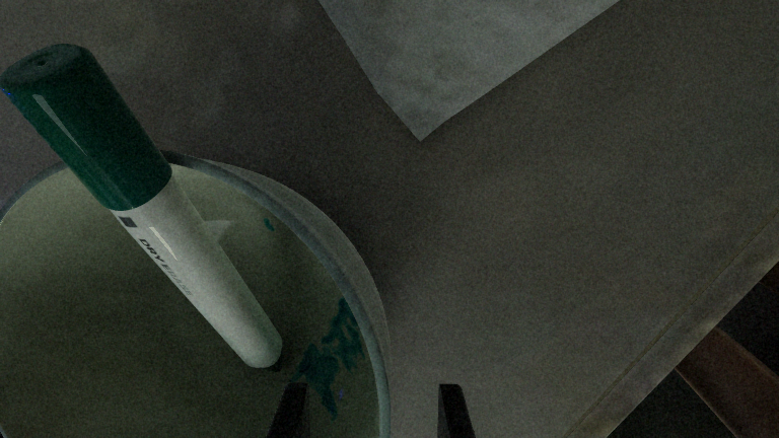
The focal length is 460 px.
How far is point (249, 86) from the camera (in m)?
0.20
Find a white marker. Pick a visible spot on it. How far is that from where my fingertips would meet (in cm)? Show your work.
Where the fingertips would meet: pixel (374, 405), depth ≈ 14.7 cm
White marker: pixel (229, 301), depth ≈ 15.6 cm
Forward = object depth - fingertip depth = 15.6 - 14.7 = 0.9 cm
Right of the fingertips ≈ -4.9 cm
Down from the fingertips ≈ -3.2 cm
Distance = √(forward² + right² + down²) = √(0.9² + (-4.9)² + (-3.2)²) = 5.9 cm
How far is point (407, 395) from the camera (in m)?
0.21
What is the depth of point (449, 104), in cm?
17.9
